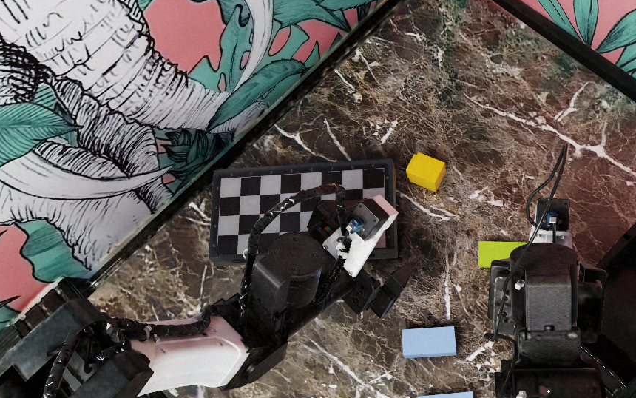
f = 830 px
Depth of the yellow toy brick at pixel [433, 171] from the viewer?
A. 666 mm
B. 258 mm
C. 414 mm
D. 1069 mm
D.
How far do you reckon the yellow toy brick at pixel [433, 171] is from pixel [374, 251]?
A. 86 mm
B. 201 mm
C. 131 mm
C.
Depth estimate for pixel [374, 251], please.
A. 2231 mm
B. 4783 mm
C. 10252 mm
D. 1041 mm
D.
